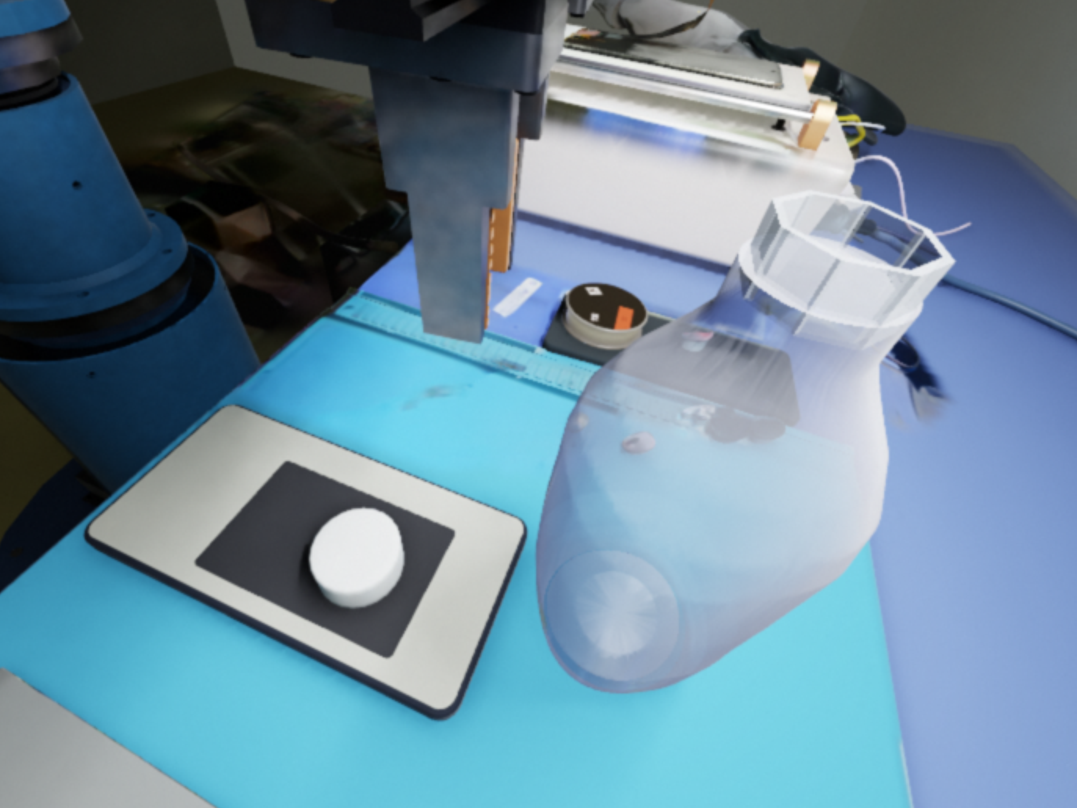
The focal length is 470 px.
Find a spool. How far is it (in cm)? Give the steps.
Location: (591, 320)
Edge pixels: (566, 306), (643, 326)
Span in the image = √((643 - 566)² + (326 - 306)²) = 80 px
True span ≈ 4.6 cm
Depth = focal length × true span / span in the image = 470 × 4.6 / 80 = 27.0 cm
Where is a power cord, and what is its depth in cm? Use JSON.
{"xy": [1076, 333], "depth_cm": 34.3}
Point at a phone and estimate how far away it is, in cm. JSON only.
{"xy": [221, 521], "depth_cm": 17.9}
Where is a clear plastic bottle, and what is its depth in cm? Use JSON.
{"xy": [643, 504], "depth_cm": 8.5}
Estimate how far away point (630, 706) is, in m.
0.158
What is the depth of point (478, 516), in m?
0.191
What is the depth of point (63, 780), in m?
0.130
